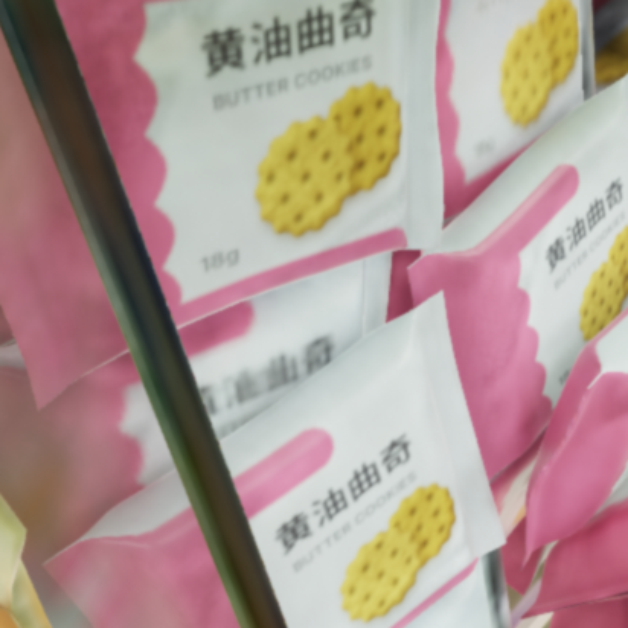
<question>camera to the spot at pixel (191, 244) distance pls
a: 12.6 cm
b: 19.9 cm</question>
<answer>a</answer>
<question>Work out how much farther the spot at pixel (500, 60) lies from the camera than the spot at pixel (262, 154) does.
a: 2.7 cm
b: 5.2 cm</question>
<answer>b</answer>
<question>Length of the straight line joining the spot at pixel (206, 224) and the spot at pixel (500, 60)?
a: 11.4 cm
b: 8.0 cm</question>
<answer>b</answer>
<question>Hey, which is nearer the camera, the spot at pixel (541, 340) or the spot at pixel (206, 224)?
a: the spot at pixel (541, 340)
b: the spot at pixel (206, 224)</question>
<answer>b</answer>
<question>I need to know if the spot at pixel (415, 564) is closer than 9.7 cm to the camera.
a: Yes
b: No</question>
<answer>b</answer>
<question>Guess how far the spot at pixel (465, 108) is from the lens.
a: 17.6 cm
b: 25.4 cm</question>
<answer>a</answer>
